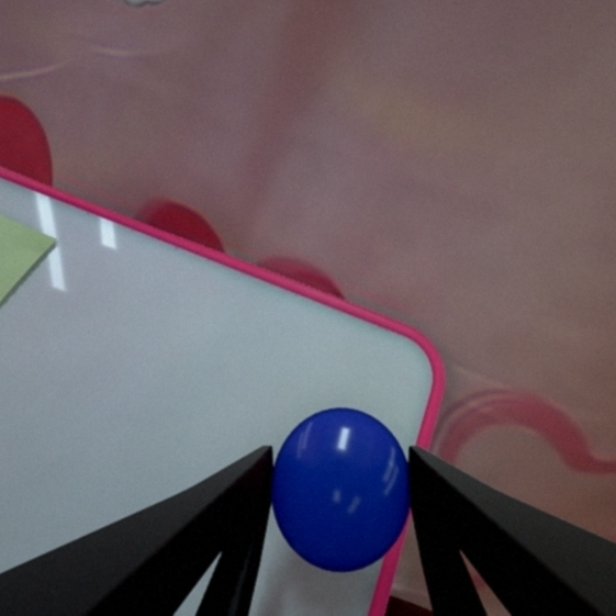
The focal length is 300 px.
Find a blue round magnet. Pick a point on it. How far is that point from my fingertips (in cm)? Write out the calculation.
Where the fingertips would meet: at (340, 466), depth ≈ 8.4 cm
Blue round magnet: at (338, 492), depth ≈ 7.7 cm
Ahead = object depth - fingertip depth = 7.7 - 8.4 = -0.7 cm
Right of the fingertips ≈ 0.0 cm
Down from the fingertips ≈ 0.3 cm
Distance = √(ahead² + right² + down²) = √((-0.7)² + 0.0² + 0.3²) = 0.8 cm
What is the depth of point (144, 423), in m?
0.137
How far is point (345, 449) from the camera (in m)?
0.082
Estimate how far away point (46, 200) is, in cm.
18.5
